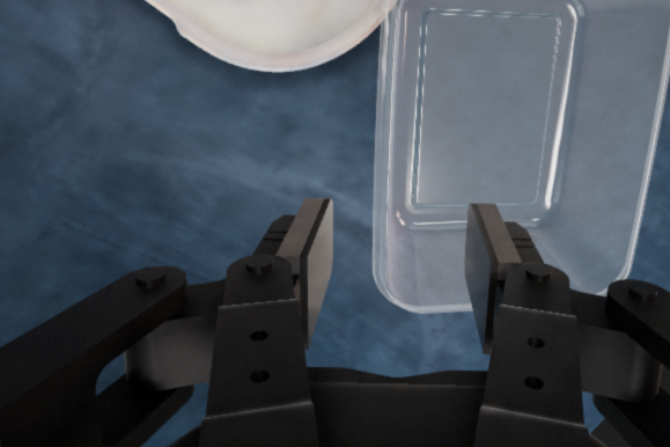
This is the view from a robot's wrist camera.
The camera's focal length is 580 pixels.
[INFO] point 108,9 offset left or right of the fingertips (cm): left: 11.5
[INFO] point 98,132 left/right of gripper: left
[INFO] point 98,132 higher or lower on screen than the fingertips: higher
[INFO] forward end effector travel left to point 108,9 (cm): 9.6
